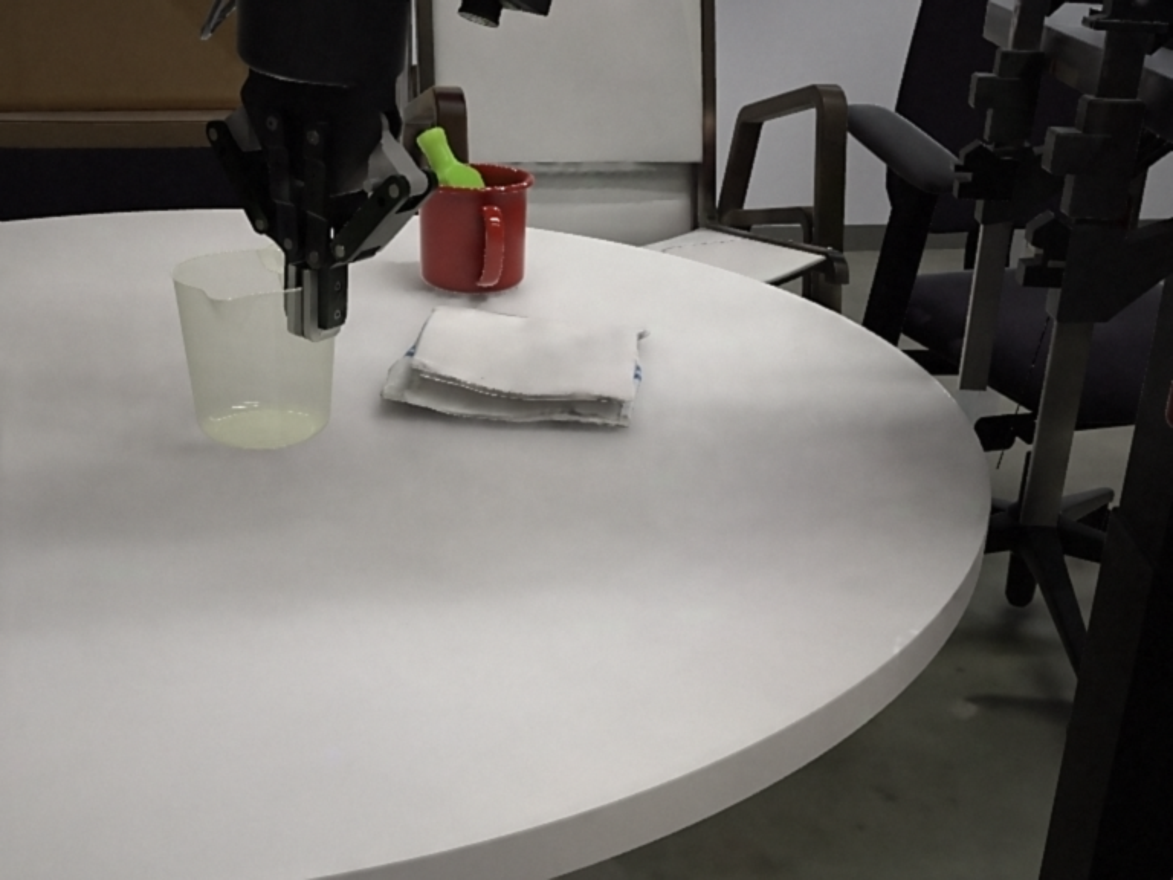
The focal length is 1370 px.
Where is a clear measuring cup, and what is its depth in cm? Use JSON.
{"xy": [286, 390], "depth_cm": 66.5}
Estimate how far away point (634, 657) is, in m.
0.55
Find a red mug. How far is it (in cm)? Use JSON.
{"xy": [489, 260], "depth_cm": 97.1}
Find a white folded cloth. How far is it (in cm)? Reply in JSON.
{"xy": [599, 373], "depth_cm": 81.1}
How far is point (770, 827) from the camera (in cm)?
162.5
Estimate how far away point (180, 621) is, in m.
0.57
